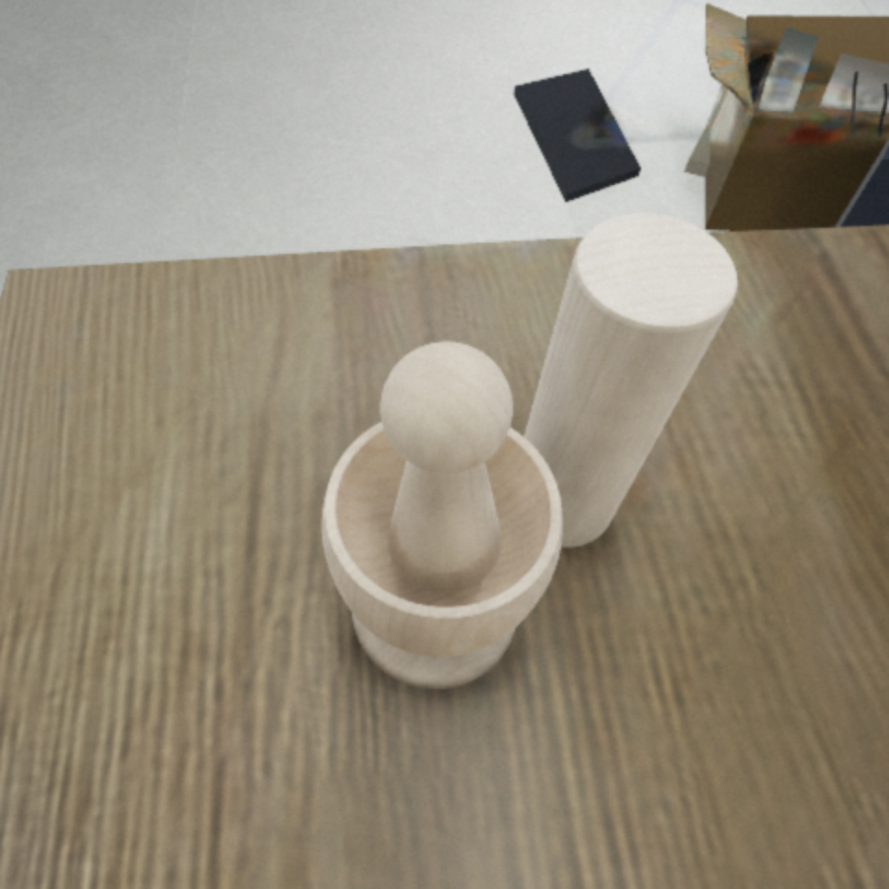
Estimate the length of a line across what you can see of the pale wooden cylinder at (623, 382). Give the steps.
True span ≈ 2.8 cm
Endpoints: (550, 341), (671, 409)
Span in the image = √((671 − 550)² + (409 − 341)²) = 139 px
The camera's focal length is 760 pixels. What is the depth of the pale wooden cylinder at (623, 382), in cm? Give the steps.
Distance = focal length × true span / span in the image = 760 × 2.8 / 139 = 15.3 cm
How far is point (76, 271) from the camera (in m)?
0.26
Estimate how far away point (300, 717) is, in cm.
17.9
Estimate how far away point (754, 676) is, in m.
0.18
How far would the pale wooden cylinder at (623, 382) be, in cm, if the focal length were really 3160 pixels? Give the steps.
Distance = focal length × true span / span in the image = 3160 × 2.8 / 139 = 63.7 cm
